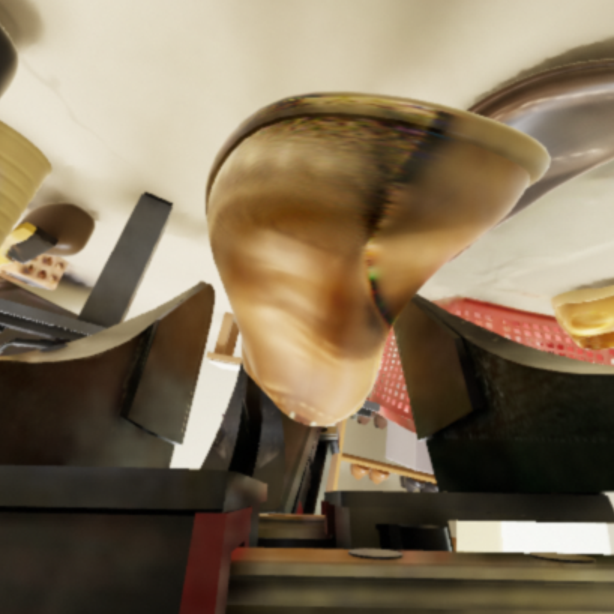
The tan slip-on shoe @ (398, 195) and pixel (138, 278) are 40 cm apart.
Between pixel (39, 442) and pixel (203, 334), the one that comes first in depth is pixel (39, 442).
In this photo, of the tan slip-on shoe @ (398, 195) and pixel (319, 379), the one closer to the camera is the tan slip-on shoe @ (398, 195).
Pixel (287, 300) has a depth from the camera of 13 cm.
